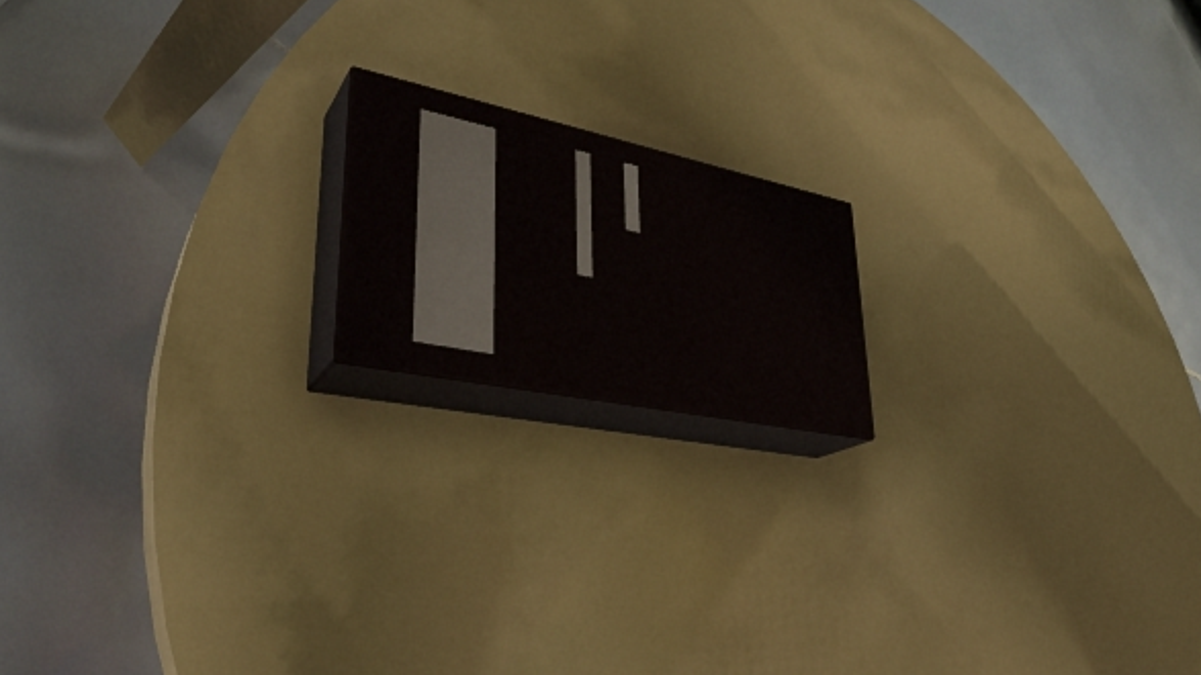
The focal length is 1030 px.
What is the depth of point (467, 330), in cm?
23.0
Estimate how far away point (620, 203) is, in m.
0.261
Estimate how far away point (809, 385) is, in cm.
27.4
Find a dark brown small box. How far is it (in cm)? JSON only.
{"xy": [434, 207], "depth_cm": 23.5}
